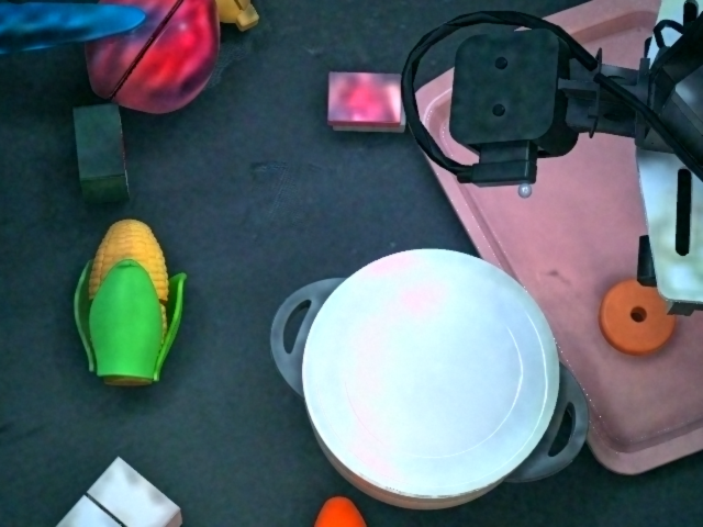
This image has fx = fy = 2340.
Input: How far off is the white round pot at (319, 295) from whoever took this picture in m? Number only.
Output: 1.079
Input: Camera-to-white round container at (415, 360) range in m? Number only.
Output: 1.069
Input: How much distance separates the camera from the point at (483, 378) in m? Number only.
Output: 1.068
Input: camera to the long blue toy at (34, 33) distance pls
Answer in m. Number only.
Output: 1.105
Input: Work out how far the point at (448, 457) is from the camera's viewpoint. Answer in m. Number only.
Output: 1.056
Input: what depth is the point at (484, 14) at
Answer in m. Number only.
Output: 0.962
